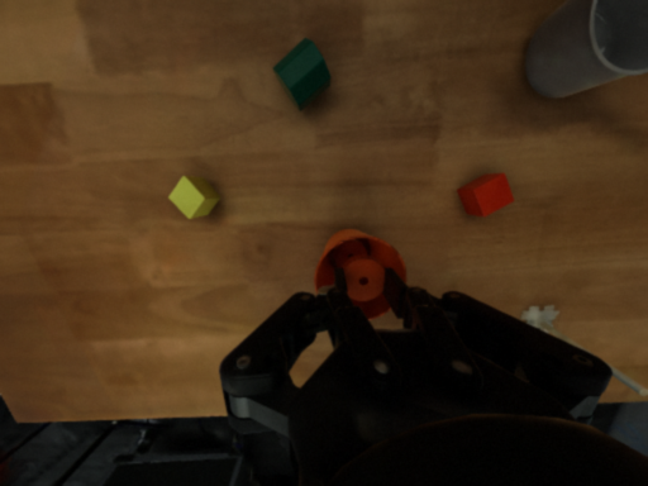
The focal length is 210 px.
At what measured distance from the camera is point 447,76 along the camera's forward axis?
0.21 m

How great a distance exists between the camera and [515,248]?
0.25 m

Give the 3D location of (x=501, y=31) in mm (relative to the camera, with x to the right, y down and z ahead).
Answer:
(171, -204, 198)

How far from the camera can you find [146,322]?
27.7cm

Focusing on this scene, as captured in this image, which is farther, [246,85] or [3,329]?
[3,329]

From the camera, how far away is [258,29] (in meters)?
0.20

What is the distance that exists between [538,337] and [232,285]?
0.897ft

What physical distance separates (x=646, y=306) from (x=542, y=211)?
211 mm

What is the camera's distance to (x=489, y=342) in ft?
0.32

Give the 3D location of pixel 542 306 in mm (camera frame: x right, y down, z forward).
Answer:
(288, 84, 272)

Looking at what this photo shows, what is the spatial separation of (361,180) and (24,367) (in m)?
0.54

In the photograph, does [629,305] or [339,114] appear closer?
[339,114]

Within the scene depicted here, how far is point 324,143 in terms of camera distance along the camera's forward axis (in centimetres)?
22.2

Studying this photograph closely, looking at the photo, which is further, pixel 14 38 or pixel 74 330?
pixel 74 330

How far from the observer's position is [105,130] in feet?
0.72

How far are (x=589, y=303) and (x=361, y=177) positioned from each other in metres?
0.34

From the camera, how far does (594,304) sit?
0.27m
